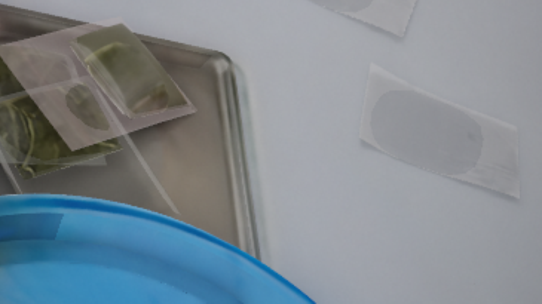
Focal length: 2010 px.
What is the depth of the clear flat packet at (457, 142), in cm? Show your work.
Physical size ≈ 9.3 cm
Edge pixels: (363, 101), (518, 169)
Size in the image = √((518 − 363)² + (169 − 101)²) = 169 px
Depth = focal length × physical size / size in the image = 2010 × 9.3 / 169 = 110.6 cm
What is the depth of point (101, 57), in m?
1.019
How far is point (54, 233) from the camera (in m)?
0.931
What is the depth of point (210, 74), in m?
1.072
